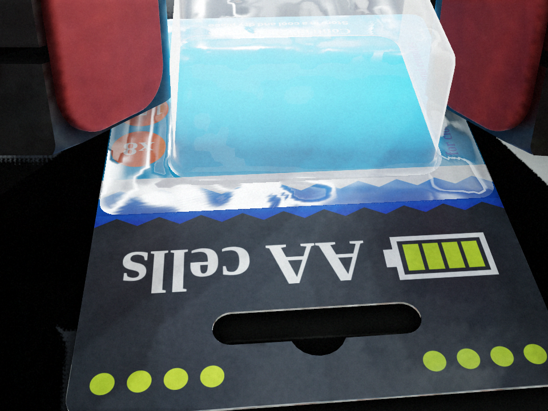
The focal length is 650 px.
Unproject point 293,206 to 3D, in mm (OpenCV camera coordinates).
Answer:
(4, 0, 136)

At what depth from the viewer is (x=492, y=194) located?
0.456ft

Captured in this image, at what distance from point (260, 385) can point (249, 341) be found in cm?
1.3

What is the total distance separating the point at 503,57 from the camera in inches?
4.88

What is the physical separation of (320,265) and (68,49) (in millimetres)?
61

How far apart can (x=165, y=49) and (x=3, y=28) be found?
0.135 ft

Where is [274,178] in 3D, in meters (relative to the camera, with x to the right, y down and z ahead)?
(0.000, -0.006, 0.142)

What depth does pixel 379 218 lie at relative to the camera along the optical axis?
0.440 feet

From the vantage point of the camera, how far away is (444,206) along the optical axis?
0.448 feet

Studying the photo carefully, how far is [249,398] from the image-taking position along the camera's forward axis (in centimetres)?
10.7

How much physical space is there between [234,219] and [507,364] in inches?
2.32

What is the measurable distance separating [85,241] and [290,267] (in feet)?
0.143

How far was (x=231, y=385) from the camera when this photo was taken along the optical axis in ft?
0.355

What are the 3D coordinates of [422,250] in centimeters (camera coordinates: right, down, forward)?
(2.9, 0.9, 12.8)

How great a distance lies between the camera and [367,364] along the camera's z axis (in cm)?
11.1

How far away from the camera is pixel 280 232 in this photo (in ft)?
0.431

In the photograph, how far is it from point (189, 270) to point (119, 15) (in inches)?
2.00

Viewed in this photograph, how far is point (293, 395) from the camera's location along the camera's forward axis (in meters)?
0.107
